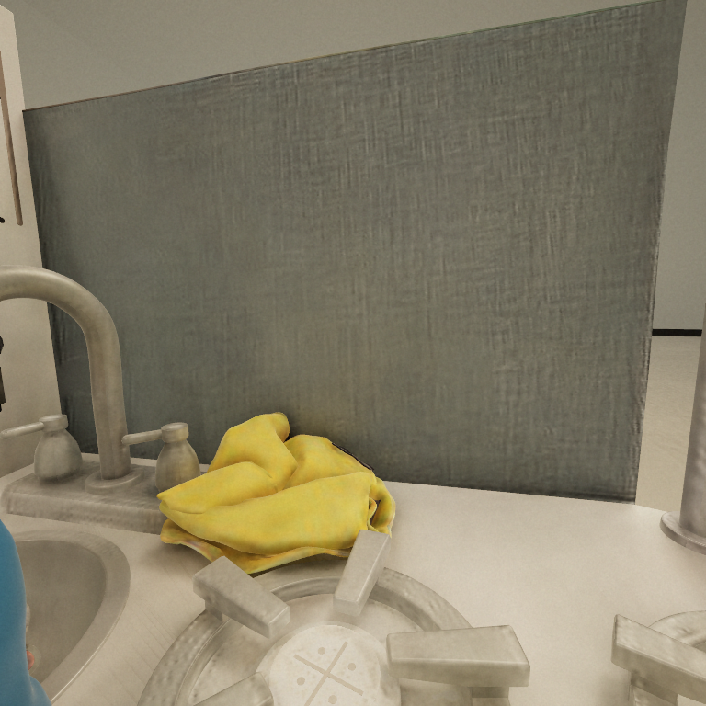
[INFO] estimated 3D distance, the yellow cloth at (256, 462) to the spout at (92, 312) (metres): 0.142
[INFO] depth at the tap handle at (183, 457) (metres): 0.261
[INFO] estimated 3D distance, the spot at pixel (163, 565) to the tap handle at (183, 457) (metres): 0.067
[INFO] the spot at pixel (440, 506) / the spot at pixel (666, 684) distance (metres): 0.148
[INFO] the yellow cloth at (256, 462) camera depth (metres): 0.247
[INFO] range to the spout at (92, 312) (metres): 0.249
